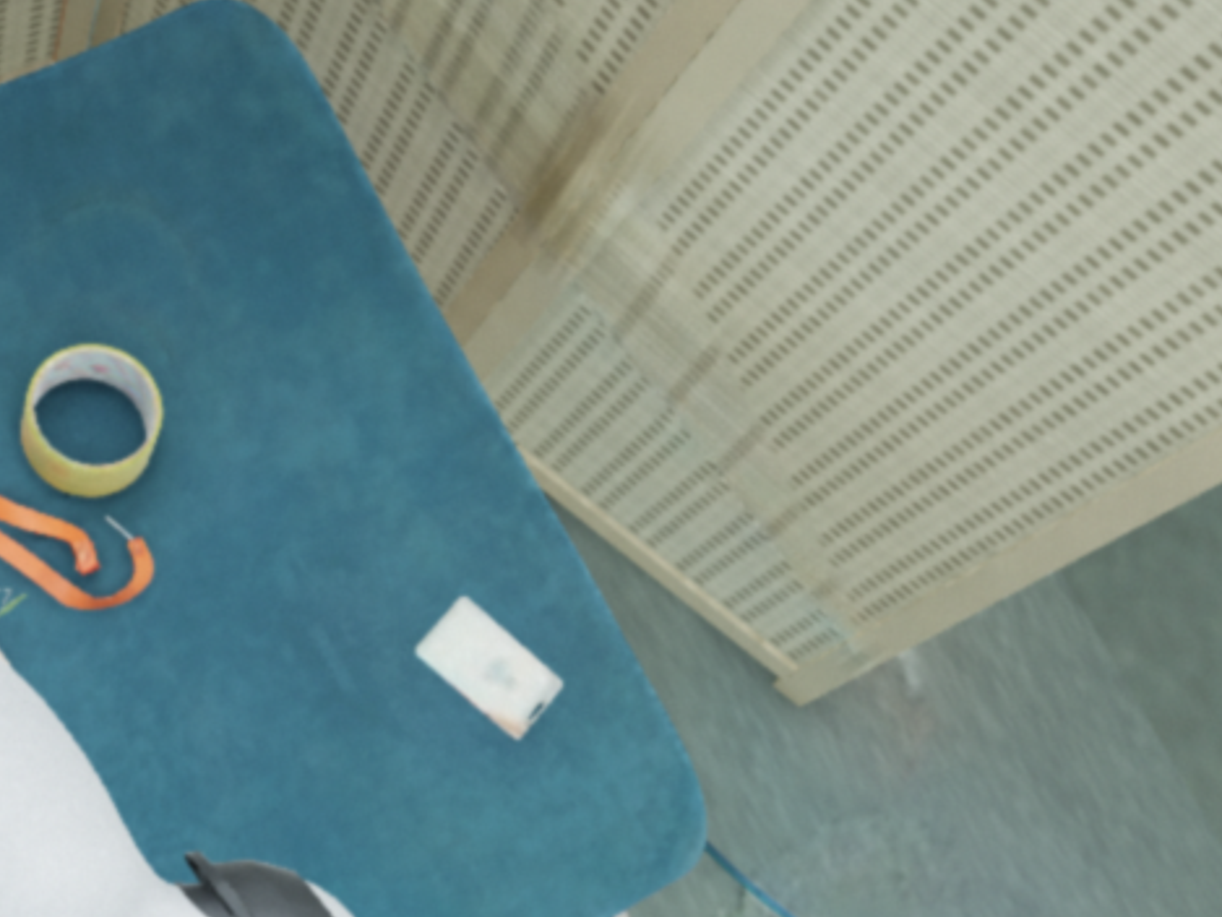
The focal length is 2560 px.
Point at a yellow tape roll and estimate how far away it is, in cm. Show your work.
Location: (58, 366)
Edge pixels: (66, 491), (114, 349)
Apparent size = sqrt((114 - 66)^2 + (491 - 349)^2) = 150 px
Actual size ≈ 10.1 cm
Depth = focal length * actual size / apparent size = 2560 * 10.1 / 150 = 172.4 cm
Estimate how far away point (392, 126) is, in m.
2.245
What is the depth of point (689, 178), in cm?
200.5
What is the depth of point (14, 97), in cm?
179.2
